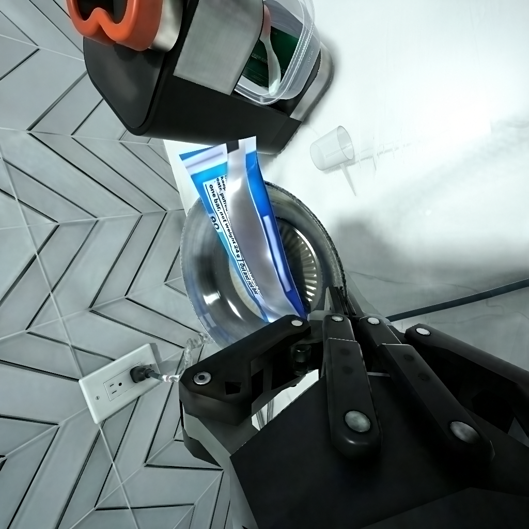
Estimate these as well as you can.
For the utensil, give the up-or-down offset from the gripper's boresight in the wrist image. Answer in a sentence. The up/down move of the end effector in its own frame that lines it up with the utensil is 8 inches up.
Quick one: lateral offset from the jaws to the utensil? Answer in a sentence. Laterally, the utensil lies away from the gripper tips by 2 inches left.
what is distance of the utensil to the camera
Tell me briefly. The utensil sits 13 inches from the camera.
